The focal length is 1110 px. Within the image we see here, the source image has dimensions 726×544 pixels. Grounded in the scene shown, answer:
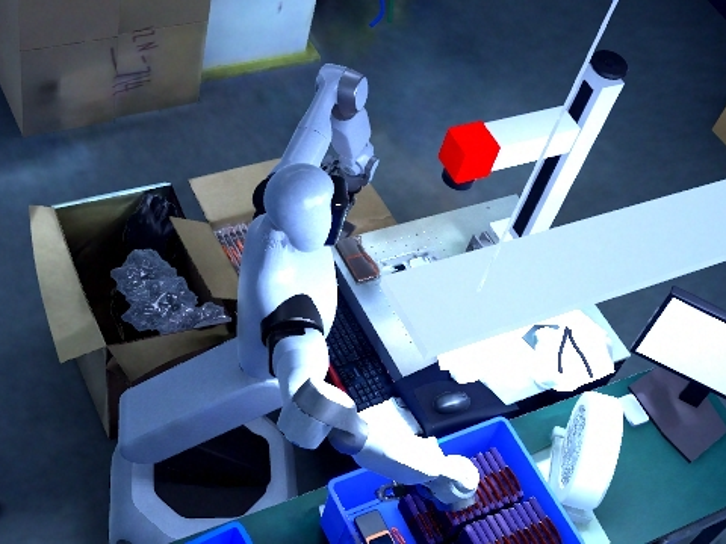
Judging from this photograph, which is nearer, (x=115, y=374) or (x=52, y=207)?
(x=115, y=374)

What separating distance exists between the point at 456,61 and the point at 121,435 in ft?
8.875

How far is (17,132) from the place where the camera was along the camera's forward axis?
13.685 ft

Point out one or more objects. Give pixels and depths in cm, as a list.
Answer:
- white desk fan [583, 485]: 261.3 cm

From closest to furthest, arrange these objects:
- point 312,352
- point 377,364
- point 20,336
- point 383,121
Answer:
point 312,352, point 377,364, point 20,336, point 383,121

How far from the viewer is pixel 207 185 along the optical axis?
11.147 feet

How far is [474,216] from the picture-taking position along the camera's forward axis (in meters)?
3.300

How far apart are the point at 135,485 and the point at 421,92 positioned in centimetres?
234.4

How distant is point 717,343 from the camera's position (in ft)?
9.258

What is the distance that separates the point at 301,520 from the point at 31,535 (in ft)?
3.378

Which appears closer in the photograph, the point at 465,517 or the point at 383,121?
the point at 465,517

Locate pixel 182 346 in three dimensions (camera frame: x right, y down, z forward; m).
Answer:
(-0.504, 0.209, 3.129)

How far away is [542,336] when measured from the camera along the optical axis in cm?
304.0

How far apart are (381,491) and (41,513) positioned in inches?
53.36

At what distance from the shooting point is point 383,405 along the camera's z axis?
2.906 m

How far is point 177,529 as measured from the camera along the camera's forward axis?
119.21 inches

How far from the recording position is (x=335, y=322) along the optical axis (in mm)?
3032

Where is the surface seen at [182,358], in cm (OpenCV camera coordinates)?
(-52.7, 25.4, 326.8)
